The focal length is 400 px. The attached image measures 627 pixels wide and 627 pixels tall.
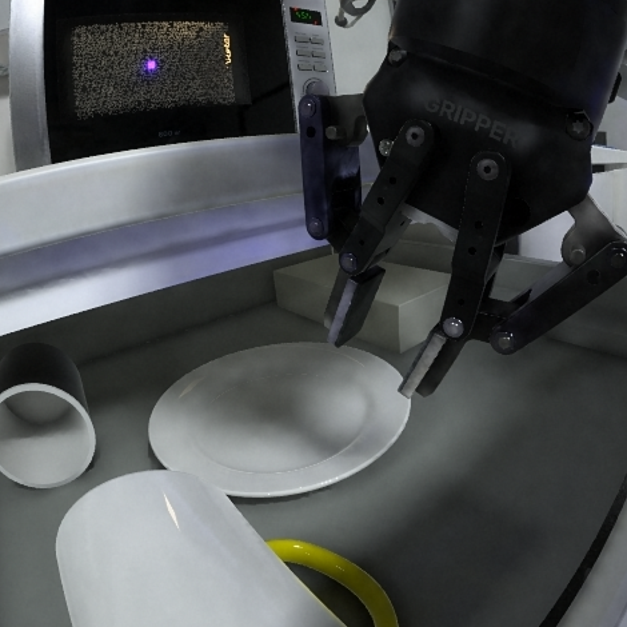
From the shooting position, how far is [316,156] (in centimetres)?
14.5

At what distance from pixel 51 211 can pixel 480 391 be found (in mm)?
304

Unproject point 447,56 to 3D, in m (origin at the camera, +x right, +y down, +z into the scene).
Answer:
(0.035, -0.066, 0.084)

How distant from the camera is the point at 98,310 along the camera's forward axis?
0.406m

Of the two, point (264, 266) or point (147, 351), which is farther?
point (264, 266)

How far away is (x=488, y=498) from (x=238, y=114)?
47.5 cm

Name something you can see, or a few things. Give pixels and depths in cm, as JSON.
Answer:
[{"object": "white plate", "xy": [271, 434], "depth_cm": 26.7}, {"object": "white mug", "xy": [156, 571], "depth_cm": 8.8}, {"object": "cup", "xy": [56, 419], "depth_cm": 28.8}]

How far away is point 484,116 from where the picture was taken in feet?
0.340

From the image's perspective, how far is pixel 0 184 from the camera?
0.127m

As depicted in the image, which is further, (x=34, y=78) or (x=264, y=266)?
(x=264, y=266)

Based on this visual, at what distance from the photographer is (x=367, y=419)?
26.5 centimetres

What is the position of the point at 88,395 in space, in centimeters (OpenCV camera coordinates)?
(-21.6, 8.3, 33.8)

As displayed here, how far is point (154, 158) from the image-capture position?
0.167 meters

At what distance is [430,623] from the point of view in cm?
12.9

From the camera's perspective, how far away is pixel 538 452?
8.43 inches

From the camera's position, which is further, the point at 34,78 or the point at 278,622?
the point at 34,78

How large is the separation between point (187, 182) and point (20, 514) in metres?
0.238
